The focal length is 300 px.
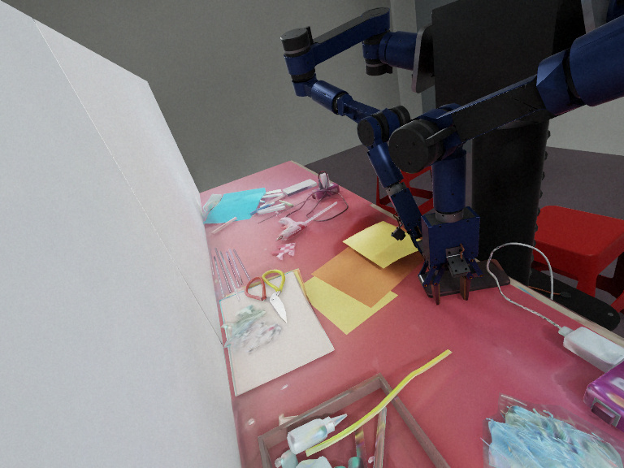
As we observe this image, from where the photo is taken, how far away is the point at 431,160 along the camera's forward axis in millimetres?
380

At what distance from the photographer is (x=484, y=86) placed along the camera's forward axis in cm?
65.7

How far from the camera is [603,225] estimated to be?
1079mm

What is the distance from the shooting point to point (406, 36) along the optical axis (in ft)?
2.784

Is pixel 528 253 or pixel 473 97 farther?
pixel 528 253

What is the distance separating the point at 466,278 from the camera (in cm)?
55.6

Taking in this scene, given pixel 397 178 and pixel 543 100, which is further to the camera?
pixel 397 178

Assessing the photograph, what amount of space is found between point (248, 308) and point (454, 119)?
0.580 meters

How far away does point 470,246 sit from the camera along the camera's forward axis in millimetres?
509

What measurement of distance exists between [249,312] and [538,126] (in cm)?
77.7

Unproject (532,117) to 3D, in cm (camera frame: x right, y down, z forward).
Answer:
(43.4, -23.0, 59.0)

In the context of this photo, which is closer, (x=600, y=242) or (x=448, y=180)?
(x=448, y=180)

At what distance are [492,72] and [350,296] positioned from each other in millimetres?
563

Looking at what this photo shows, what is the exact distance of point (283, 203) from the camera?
1.246m

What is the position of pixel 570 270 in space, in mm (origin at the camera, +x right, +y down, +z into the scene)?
(896, 125, 1038)

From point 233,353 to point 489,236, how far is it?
0.728 meters

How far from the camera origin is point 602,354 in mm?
415
